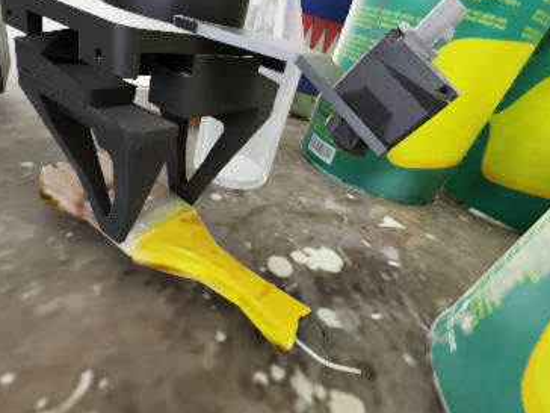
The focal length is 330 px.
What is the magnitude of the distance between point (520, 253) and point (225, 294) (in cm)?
13.3

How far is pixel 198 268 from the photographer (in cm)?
15.3

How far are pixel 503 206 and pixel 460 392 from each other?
268 millimetres

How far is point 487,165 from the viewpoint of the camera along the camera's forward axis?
367 mm

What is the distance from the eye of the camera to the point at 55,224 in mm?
177

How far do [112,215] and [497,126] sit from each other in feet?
1.236

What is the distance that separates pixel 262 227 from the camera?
0.239m

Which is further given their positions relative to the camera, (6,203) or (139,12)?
(6,203)

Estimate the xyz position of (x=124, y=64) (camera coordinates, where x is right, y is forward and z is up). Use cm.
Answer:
(-4.1, 8.3, 3.8)

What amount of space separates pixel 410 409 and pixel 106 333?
140mm

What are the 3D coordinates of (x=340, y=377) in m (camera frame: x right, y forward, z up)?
(0.029, 0.158, -0.079)

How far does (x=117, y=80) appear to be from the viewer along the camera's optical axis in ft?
0.365

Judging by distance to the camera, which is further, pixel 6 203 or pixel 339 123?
pixel 6 203

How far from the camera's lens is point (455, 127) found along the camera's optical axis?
1.018 feet

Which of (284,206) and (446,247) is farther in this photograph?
(446,247)

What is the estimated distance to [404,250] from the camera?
10.79 inches

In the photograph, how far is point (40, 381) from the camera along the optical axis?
0.112m

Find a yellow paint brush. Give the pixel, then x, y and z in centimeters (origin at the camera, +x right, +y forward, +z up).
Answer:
(157, 247), at (-5.8, 15.3, -2.0)
